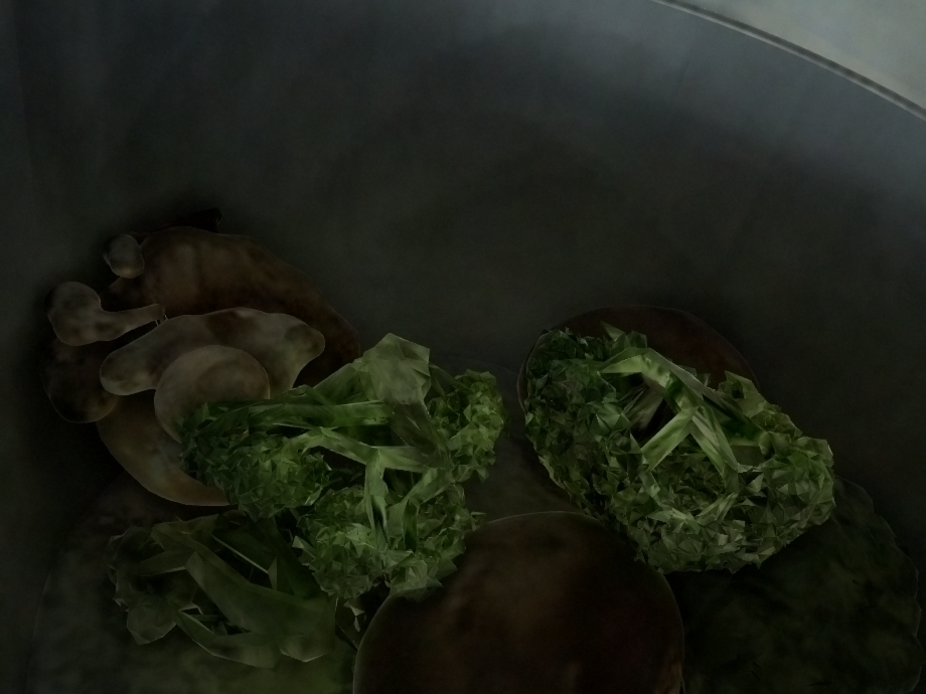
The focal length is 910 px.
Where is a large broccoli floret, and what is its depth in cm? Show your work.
Location: (586, 427)
Edges: (526, 399), (817, 524)
Size in pixels = sqrt((817 - 526)^2 + (524 - 399)^2) = 317 px
Physical size ≈ 5.4 cm
Distance = focal length * physical size / size in pixels = 910 * 5.4 / 317 = 15.5 cm
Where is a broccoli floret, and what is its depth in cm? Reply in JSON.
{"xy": [388, 418], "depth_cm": 15.6}
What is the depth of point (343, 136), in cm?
21.1
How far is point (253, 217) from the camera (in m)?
0.211
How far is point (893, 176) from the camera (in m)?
0.194
